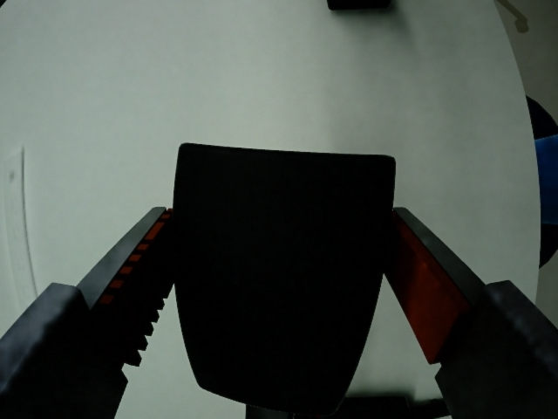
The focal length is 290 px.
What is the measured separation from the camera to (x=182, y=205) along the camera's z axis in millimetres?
61

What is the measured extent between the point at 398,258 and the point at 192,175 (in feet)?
0.163

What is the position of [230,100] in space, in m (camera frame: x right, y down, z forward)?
(-0.039, -0.087, 0.216)

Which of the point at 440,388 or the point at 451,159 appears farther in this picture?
the point at 451,159

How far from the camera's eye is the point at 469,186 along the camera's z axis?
18.1cm

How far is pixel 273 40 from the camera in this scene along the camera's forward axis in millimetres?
206

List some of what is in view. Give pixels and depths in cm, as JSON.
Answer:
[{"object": "black seat belt buckle", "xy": [313, 264], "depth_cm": 5.6}]

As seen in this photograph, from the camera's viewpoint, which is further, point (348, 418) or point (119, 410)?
point (119, 410)

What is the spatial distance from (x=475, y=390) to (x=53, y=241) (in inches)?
15.31

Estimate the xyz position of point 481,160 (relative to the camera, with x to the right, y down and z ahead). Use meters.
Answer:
(0.154, -0.037, 0.177)

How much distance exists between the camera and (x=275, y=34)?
8.09 inches

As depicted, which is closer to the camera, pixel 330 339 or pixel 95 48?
pixel 330 339

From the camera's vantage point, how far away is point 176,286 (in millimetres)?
65

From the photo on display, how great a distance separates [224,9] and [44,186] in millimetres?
294

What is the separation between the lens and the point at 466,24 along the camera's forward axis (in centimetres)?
17.0

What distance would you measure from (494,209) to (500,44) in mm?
144

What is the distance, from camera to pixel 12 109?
29.4 centimetres

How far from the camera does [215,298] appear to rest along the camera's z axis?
2.43 inches
